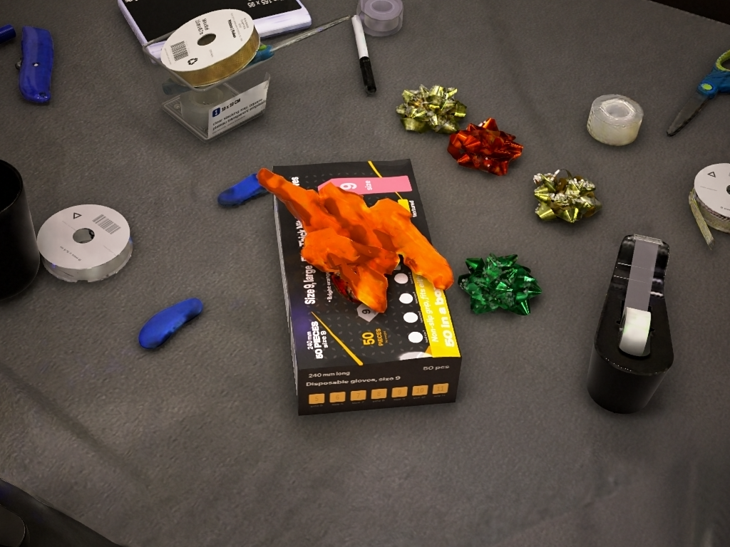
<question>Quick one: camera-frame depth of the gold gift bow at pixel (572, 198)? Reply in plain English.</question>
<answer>Around 1022 mm.</answer>
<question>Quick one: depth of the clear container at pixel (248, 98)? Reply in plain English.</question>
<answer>Around 1081 mm.</answer>
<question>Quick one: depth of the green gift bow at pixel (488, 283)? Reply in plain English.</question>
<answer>Around 944 mm.</answer>
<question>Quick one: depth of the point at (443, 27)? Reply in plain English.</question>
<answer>Around 1252 mm.</answer>
